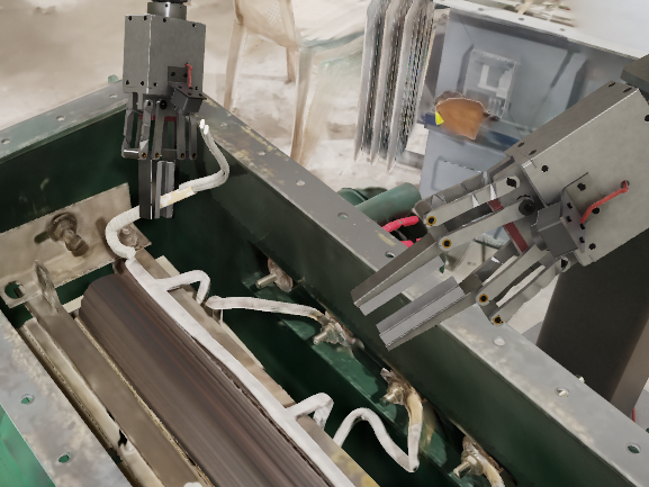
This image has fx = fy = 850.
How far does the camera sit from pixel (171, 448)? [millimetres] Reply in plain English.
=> 838 mm.
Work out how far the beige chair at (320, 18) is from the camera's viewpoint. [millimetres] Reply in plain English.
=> That's 2219 mm.
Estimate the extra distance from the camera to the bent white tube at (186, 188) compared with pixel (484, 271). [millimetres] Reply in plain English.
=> It's 325 mm deeper.
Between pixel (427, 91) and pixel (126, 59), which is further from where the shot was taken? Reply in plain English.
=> I think pixel (427, 91).
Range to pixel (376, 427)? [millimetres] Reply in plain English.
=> Approximately 872 mm.
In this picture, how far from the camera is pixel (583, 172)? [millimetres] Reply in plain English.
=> 524 mm, roughly.
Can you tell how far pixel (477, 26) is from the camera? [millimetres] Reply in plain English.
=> Close to 1734 mm.
